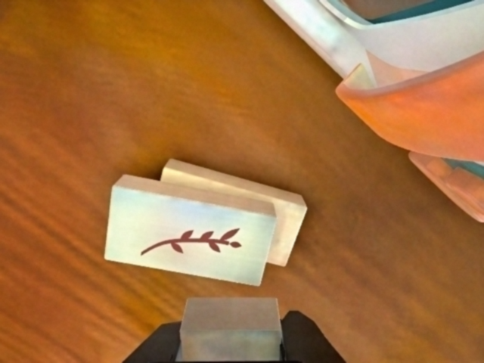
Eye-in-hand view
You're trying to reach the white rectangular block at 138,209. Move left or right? Left.
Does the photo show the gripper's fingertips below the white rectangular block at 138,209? Yes.
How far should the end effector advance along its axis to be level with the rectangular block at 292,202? Approx. 3.8cm.
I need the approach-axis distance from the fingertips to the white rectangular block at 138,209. Approx. 2.1cm.
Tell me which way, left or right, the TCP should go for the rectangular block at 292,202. Right.
